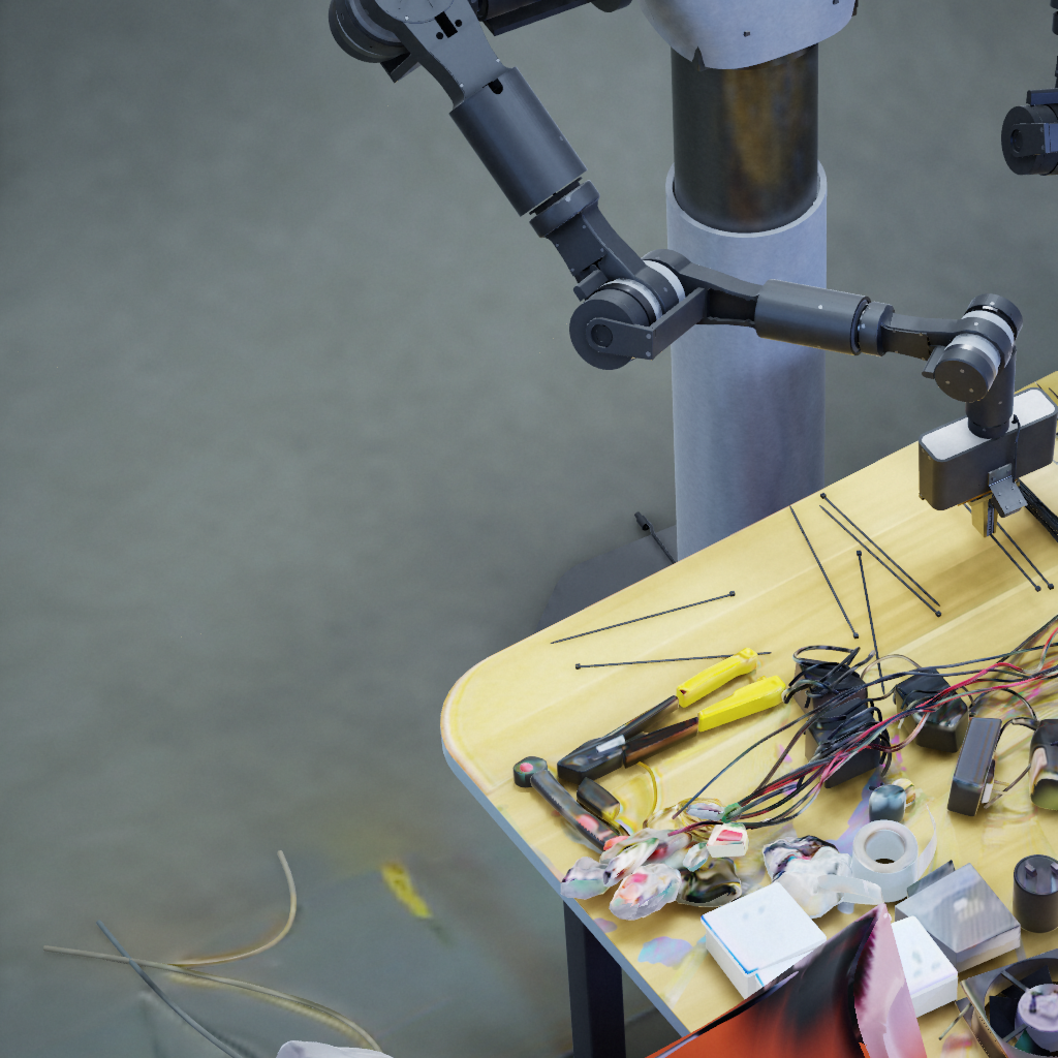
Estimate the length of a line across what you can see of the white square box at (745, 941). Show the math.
Physical size ≈ 9.4 cm
Edges: (717, 962), (797, 904)
Size in pixels = √((797 - 717)² + (962 - 904)²) = 99 px
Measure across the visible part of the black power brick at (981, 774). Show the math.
Physical size ≈ 10.0 cm
Edges: (973, 816), (994, 718)
Size in pixels = √((994 - 973)² + (816 - 718)²) = 100 px
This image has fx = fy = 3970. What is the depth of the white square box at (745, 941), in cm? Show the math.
Distance from the camera = focal length × physical size / size in pixels = 3970 × 9.4 / 99 = 376.9 cm
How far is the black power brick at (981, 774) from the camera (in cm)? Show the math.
Distance from the camera = focal length × physical size / size in pixels = 3970 × 10.0 / 100 = 397.0 cm
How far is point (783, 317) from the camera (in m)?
3.91
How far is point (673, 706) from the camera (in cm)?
395.6
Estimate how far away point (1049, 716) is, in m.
3.95
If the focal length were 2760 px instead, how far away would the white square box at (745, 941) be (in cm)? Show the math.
Distance from the camera = focal length × physical size / size in pixels = 2760 × 9.4 / 99 = 262.1 cm
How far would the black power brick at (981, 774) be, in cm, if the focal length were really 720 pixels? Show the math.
Distance from the camera = focal length × physical size / size in pixels = 720 × 10.0 / 100 = 72.0 cm
